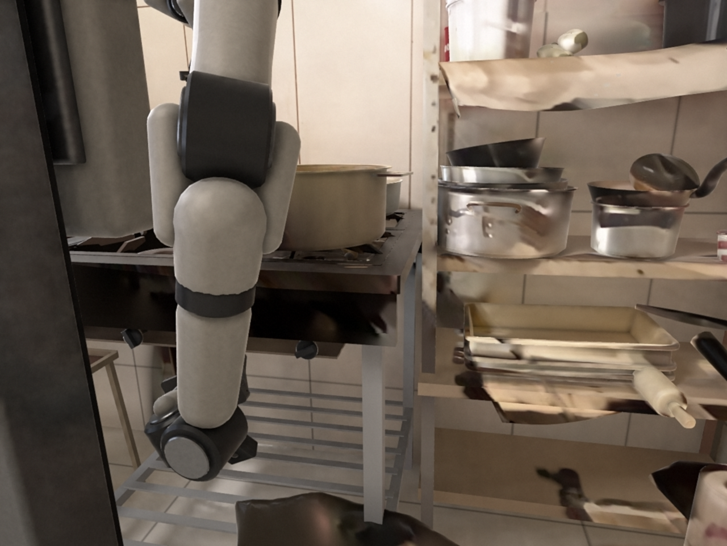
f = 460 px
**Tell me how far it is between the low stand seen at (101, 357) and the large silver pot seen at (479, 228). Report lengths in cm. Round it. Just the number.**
108

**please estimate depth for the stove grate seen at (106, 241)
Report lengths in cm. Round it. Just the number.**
90

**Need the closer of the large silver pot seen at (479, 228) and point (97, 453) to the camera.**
point (97, 453)

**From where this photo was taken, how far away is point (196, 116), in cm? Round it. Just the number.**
33

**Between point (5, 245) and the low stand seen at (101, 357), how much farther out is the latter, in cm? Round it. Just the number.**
90

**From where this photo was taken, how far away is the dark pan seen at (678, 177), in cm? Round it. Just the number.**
94

